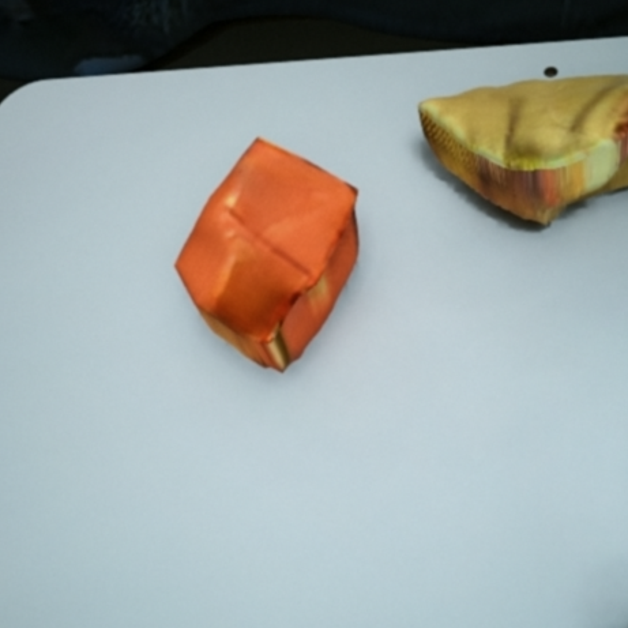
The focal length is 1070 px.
(1) So how far away from us is the yellow bag seen at (529,135) in this picture? (in centimeters) Round it. Format: JSON
Solution: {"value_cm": 47}
(2) Measure the straight-line distance from the yellow bag seen at (529,135) to the orange bag seen at (284,240). (in centimeters) Round it. Format: JSON
Solution: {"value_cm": 12}
(3) From this vantage point, how far off is the orange bag seen at (284,240)? (in centimeters) Round it. Format: JSON
Solution: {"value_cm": 47}
(4) What's the z-distance of pixel (525,557) from the camera? (in centimeters) Round it. Format: JSON
Solution: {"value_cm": 45}
